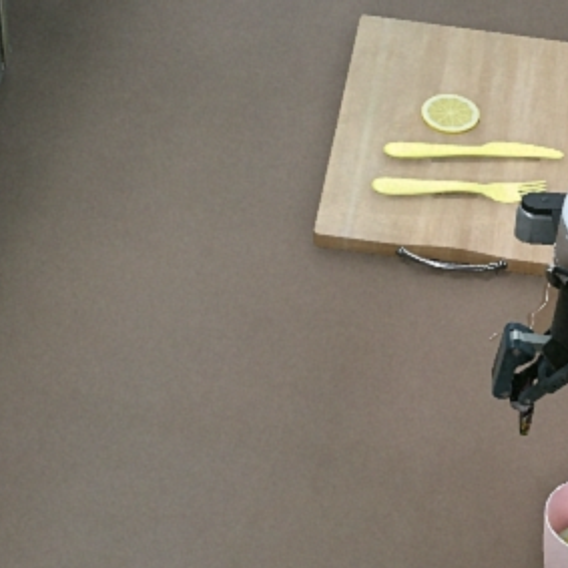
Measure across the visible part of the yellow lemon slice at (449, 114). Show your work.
Real span ≈ 5.7 cm
Edges: (421, 114), (479, 114)
Span in pixels = 479 − 421 = 58 px
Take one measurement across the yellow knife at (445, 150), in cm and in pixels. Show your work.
Real span ≈ 16.5 cm
Edges: (383, 150), (553, 150)
Span in pixels = 553 − 383 = 170 px
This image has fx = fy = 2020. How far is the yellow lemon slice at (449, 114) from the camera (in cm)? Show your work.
Depth = focal length × real span ÷ span in pixels = 2020 × 5.7 ÷ 58 = 198.5 cm
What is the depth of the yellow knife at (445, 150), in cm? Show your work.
Depth = focal length × real span ÷ span in pixels = 2020 × 16.5 ÷ 170 = 196.1 cm
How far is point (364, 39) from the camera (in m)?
2.043
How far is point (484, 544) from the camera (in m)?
1.640
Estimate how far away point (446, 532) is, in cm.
164.4
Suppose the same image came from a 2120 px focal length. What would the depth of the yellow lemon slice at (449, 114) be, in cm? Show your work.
Depth = focal length × real span ÷ span in pixels = 2120 × 5.7 ÷ 58 = 208.3 cm
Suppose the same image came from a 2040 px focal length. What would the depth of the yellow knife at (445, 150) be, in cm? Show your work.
Depth = focal length × real span ÷ span in pixels = 2040 × 16.5 ÷ 170 = 198.0 cm
